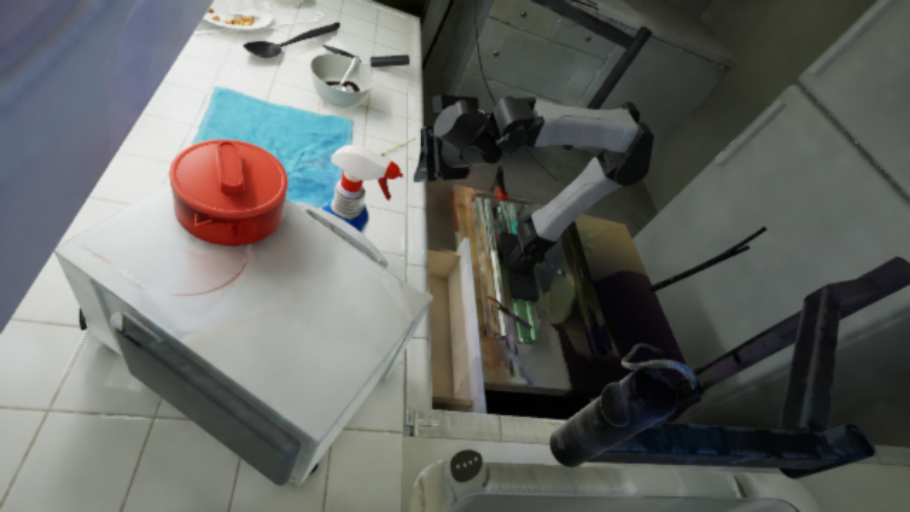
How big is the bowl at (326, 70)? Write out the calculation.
Real size ≈ 14.3 cm
Edge pixels: (310, 66), (366, 94)
Size in pixels = √((366 - 310)² + (94 - 66)²) = 63 px
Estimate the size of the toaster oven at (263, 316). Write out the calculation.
Real size ≈ 34.4 cm
Edge pixels: (122, 209), (366, 395)
Size in pixels = √((366 - 122)² + (395 - 209)²) = 307 px
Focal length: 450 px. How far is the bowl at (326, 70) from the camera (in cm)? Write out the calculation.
Distance = focal length × real size / size in pixels = 450 × 14.3 / 63 = 102.1 cm
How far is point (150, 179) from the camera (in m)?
0.774
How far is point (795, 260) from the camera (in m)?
1.481
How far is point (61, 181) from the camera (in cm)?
17.0
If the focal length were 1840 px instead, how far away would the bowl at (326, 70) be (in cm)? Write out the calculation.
Distance = focal length × real size / size in pixels = 1840 × 14.3 / 63 = 417.7 cm
